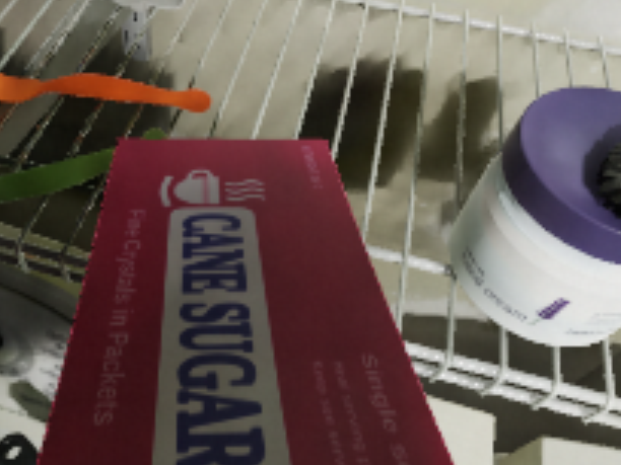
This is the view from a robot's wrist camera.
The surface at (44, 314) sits 45.3 cm from the camera.
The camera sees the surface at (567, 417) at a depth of 108.2 cm.
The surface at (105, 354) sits 10.8 cm from the camera.
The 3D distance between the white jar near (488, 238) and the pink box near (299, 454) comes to 21.3 cm.
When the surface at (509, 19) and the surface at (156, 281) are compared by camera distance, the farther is the surface at (509, 19).
